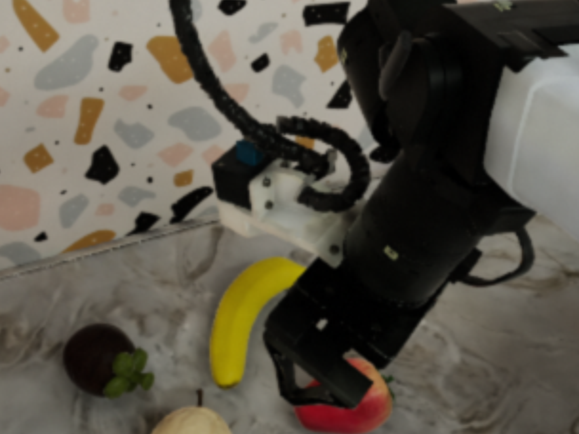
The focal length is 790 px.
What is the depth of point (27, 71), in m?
0.66
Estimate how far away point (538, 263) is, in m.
0.80
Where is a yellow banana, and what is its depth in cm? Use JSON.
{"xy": [229, 353], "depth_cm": 65.7}
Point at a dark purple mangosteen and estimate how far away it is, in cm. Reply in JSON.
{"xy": [98, 372], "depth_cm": 61.1}
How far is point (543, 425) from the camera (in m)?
0.65
